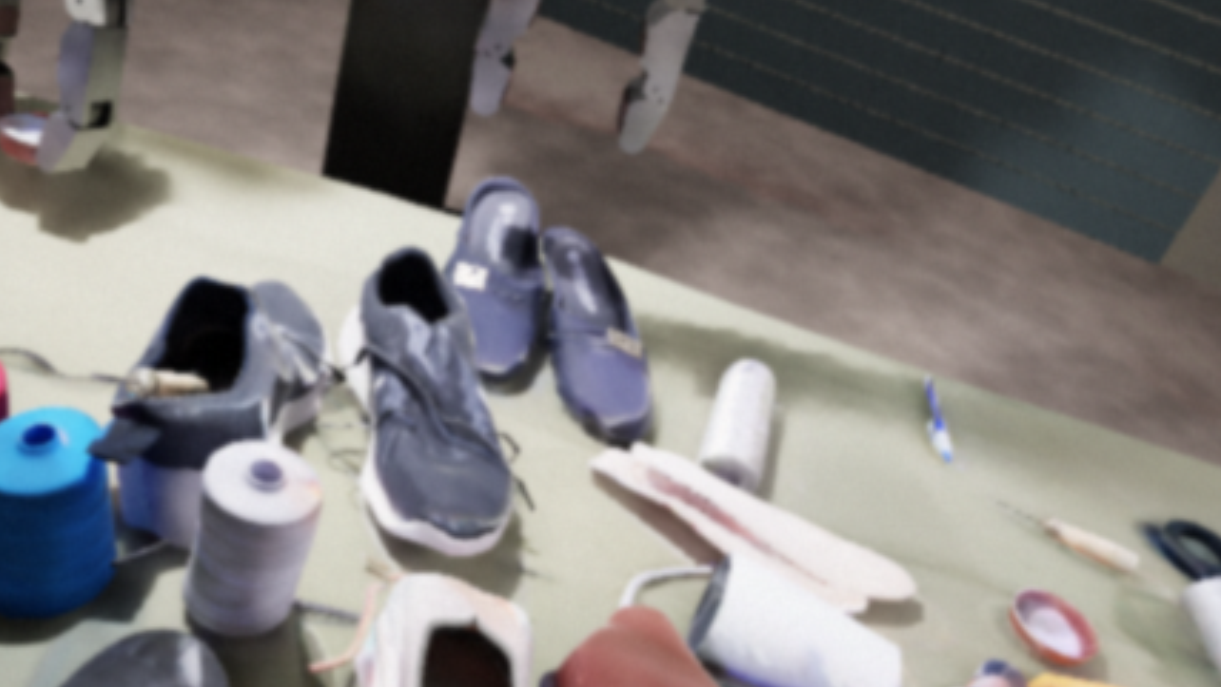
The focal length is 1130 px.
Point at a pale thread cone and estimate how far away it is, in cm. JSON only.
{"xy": [249, 534], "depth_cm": 54.8}
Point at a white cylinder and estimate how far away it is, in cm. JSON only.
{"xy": [805, 657], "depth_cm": 66.2}
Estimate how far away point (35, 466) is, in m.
0.578
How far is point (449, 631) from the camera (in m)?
0.653
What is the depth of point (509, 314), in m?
0.897
